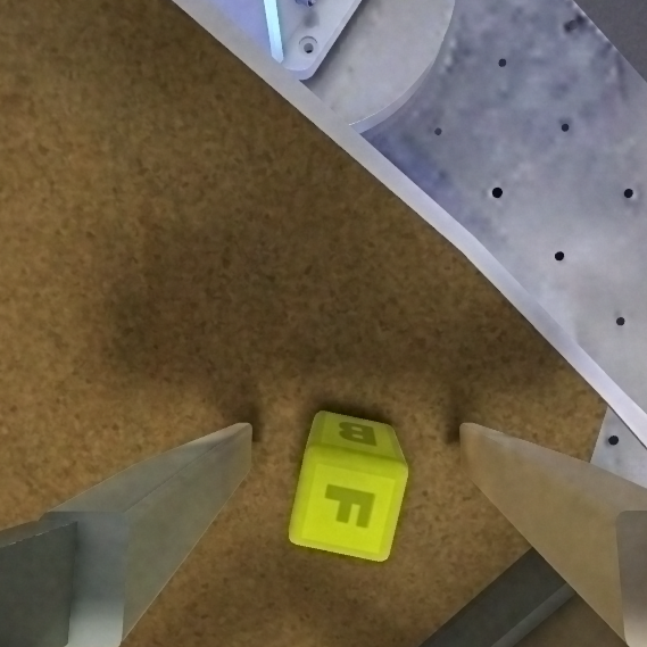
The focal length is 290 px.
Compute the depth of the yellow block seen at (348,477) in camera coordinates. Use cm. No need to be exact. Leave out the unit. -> 9
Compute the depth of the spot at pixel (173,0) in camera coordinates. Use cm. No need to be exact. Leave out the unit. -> 12
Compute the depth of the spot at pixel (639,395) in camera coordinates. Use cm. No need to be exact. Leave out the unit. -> 30
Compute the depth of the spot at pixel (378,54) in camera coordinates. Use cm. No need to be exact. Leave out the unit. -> 28
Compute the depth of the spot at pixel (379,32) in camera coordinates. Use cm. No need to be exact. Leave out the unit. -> 28
